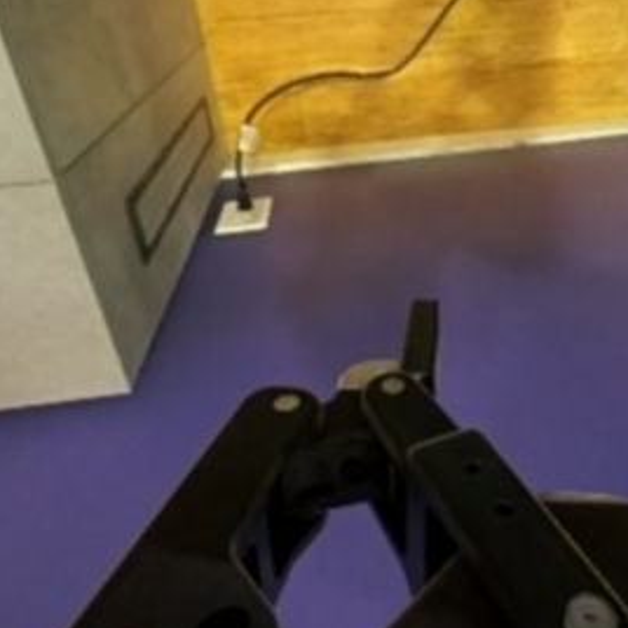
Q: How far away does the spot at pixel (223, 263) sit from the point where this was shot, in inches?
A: 37.0 inches
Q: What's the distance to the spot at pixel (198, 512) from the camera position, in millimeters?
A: 93 millimeters
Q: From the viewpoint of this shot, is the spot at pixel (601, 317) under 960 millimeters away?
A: yes
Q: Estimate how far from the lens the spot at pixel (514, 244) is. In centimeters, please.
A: 83.7 centimeters
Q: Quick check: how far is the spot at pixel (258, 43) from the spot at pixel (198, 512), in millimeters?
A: 1244 millimeters
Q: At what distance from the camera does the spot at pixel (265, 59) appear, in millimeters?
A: 1225 millimeters
